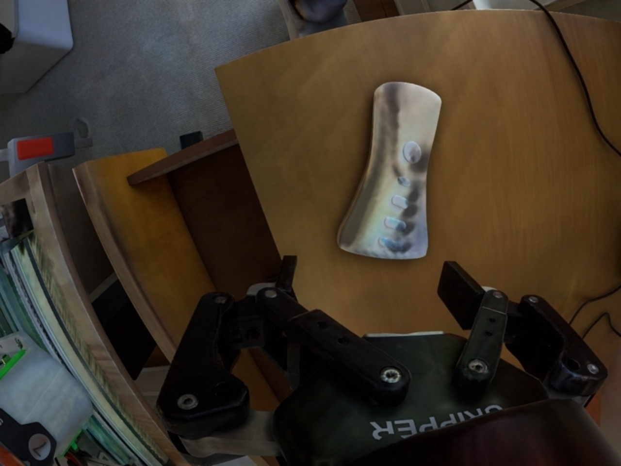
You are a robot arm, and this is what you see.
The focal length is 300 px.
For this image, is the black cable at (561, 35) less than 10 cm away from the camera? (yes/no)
no
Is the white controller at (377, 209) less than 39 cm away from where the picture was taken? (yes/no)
yes
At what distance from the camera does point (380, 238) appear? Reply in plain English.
The depth is 19.2 cm.
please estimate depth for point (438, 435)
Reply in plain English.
Somewhere near 3.3 cm.
